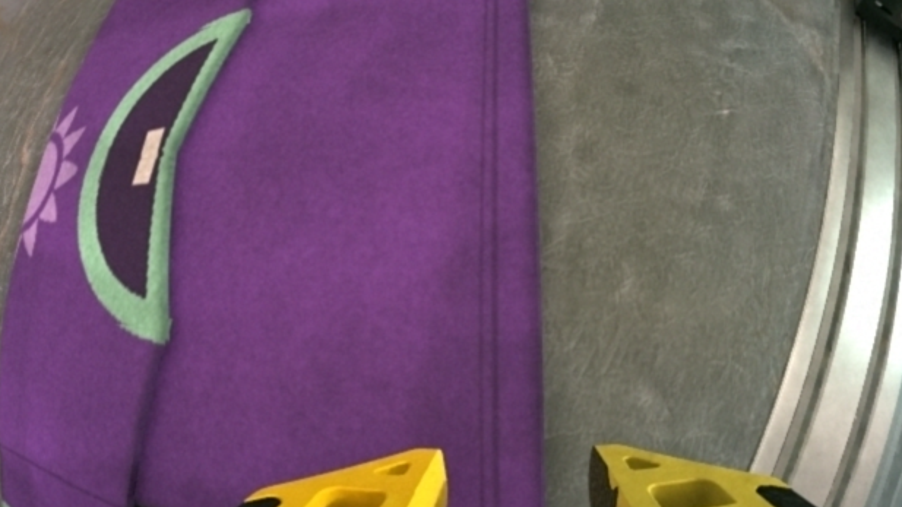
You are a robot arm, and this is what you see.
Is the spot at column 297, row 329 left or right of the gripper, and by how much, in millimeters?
73 mm left
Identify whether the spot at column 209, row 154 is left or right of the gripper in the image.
left
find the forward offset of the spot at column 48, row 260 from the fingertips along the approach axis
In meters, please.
around 0.07 m
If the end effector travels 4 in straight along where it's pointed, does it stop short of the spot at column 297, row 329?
nope
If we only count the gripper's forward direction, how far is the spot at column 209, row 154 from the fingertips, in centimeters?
around 10 cm
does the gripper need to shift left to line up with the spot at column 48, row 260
yep
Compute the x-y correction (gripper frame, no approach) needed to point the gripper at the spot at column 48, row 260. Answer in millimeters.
227 mm left, 20 mm up
